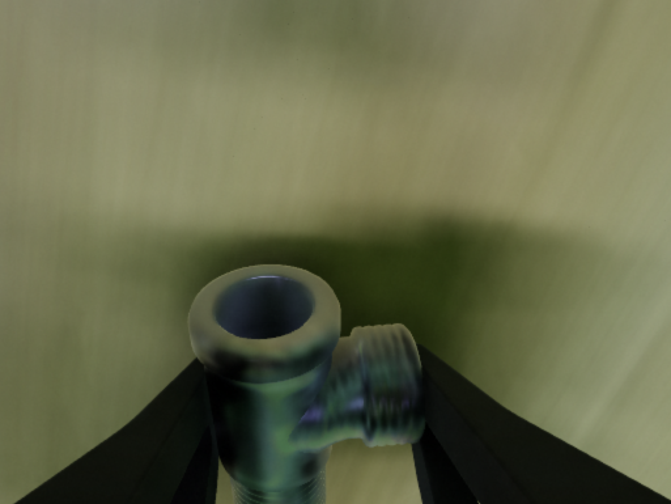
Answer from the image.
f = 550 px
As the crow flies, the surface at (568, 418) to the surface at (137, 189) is 12 cm.
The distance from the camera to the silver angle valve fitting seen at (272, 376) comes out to 9 cm.
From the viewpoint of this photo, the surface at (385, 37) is 10 cm away.
